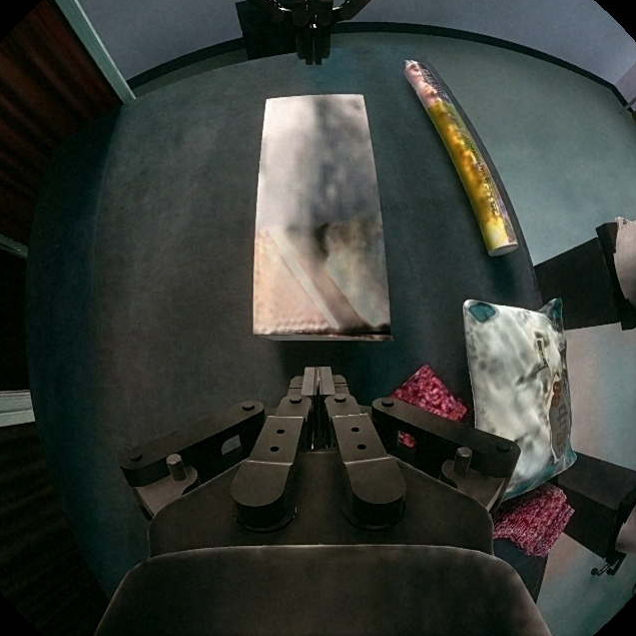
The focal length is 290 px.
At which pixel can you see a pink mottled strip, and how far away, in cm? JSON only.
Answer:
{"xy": [547, 545], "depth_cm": 23.5}

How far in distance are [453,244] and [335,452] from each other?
0.928 ft

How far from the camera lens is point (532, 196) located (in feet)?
3.555

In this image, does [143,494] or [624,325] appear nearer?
[143,494]

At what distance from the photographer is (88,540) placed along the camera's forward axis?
9.59 inches

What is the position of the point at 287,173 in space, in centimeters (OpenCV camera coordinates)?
(-2.2, -10.3, 18.9)

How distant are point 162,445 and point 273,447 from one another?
3.8cm

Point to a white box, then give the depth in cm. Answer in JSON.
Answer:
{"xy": [319, 161], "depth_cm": 19.0}

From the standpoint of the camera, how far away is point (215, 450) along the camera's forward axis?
87mm

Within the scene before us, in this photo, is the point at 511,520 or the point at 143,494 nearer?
the point at 143,494

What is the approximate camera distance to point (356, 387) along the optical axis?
0.897 feet

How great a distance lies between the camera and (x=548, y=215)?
107.2 centimetres

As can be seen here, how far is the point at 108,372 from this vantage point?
276 millimetres

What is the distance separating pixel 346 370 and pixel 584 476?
2.195 feet

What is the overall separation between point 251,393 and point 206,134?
0.331 m

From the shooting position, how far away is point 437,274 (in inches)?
11.28

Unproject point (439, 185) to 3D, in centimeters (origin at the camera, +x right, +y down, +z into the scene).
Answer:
(14.4, -15.8, 30.0)

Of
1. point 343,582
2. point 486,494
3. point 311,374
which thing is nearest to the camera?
point 343,582

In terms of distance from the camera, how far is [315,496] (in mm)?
62
